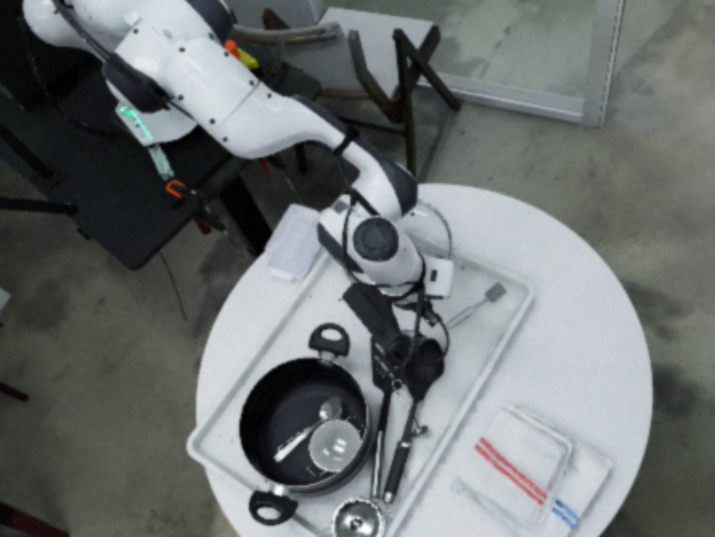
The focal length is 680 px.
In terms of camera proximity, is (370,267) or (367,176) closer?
(370,267)

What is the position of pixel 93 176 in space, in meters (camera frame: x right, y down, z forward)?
(-0.609, -0.213, 1.579)

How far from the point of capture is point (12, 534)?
208.7cm

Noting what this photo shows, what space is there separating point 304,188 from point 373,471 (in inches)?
58.88

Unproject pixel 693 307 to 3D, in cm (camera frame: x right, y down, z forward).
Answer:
(101.5, 12.0, 202.2)

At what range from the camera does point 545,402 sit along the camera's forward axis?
4.131 feet

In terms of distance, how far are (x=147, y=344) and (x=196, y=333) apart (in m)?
0.181

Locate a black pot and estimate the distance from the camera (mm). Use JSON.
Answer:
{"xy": [270, 415], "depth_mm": 1345}

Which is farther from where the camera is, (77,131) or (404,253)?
(77,131)

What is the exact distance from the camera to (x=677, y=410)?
188.0 centimetres

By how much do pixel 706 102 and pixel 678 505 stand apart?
1426mm

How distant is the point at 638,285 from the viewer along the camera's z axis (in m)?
2.094

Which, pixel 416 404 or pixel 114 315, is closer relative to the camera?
pixel 416 404

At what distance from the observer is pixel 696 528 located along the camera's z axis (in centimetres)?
172.3

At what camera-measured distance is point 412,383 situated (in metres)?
1.321

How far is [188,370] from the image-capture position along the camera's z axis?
2.257 m

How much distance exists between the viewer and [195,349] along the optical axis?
2293mm

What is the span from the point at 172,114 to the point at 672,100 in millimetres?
1828

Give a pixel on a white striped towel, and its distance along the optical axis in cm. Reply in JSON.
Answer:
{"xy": [590, 476], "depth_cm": 115.9}
